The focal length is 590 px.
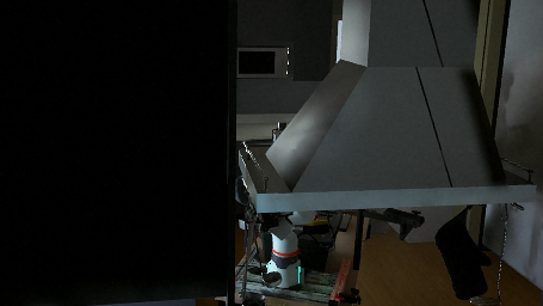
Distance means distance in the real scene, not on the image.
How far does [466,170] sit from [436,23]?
1.264ft

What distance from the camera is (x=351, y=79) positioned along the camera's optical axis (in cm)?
144.9

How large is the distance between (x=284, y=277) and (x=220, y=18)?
156.9 centimetres

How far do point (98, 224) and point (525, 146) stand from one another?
3.964 feet

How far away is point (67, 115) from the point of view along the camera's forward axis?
51.38 inches

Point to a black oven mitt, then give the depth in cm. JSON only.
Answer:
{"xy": [457, 239], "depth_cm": 190.8}

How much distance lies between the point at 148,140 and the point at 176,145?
6.4cm

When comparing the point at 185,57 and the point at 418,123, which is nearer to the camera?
the point at 185,57

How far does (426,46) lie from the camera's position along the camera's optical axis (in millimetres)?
1409

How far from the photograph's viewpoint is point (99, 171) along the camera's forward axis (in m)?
1.35

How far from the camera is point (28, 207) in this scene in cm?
133.8

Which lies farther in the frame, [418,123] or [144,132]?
[418,123]

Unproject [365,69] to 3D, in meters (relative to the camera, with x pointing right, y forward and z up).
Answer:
(0.224, 1.396, 0.197)

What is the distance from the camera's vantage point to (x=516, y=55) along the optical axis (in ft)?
5.74

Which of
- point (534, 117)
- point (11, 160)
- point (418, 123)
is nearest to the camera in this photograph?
point (11, 160)

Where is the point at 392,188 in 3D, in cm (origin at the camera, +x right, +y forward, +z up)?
(30.4, 148.4, -8.9)

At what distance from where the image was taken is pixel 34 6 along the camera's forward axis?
123.8 centimetres

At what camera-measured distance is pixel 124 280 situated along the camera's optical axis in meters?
1.43

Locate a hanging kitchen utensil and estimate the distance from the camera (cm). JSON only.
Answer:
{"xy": [270, 280], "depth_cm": 182.9}
